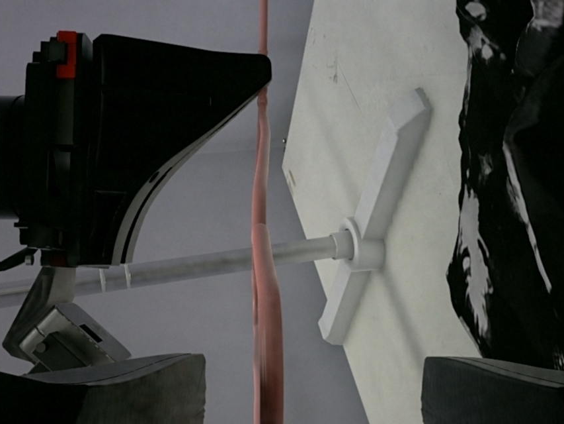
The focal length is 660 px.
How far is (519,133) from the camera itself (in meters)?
0.338

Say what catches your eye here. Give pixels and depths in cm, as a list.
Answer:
- pink hanger [268, 370]: 11.1 cm
- clothes rack [363, 242]: 65.0 cm

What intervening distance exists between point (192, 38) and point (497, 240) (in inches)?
21.64

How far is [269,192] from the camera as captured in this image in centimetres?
97.1

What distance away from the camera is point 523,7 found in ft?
1.215

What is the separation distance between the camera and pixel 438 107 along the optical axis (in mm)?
524

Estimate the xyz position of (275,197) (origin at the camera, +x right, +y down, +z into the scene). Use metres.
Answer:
(-0.010, -0.022, 0.967)

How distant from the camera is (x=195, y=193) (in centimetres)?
95.2

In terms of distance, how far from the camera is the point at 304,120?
33.96 inches

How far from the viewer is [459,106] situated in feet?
1.618

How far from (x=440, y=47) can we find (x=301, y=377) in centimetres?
45.3

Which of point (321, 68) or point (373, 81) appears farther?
point (321, 68)

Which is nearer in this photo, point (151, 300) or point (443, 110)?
point (443, 110)

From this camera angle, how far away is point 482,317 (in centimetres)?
42.9

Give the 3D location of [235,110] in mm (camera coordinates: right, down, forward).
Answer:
(-22, -48, 314)

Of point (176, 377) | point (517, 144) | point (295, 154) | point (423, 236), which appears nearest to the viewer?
point (176, 377)

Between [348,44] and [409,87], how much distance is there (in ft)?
0.475

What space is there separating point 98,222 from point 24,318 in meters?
0.057
